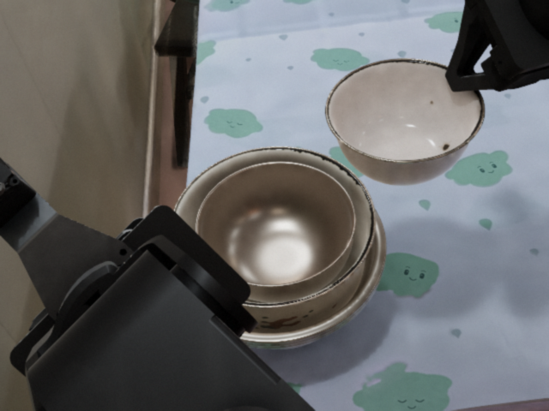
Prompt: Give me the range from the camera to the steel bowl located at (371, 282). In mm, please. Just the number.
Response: 492

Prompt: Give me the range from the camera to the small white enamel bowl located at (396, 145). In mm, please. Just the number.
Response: 482

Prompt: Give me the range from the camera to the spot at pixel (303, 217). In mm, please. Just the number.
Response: 569

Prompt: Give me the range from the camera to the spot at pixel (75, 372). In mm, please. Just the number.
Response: 203

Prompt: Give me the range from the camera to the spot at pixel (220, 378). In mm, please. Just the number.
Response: 196

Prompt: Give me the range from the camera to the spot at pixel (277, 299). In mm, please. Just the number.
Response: 486

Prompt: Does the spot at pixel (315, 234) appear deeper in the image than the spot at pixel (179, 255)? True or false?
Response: true

